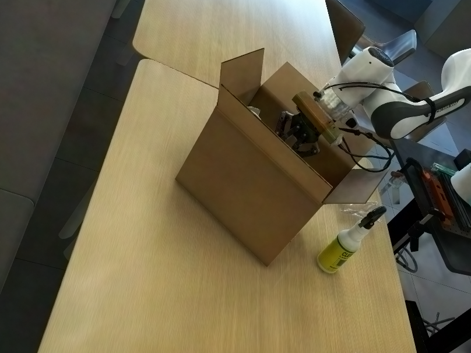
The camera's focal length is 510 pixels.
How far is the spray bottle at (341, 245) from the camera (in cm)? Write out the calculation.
Physical size ≈ 6.4 cm
Edges: (334, 237), (351, 255)
Size in pixels = √((351 − 334)² + (255 − 237)²) = 25 px
Distance from the camera = focal length × physical size / size in pixels = 510 × 6.4 / 25 = 130.6 cm
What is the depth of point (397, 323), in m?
1.420
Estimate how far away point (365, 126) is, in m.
2.705
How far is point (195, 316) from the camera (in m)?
1.093
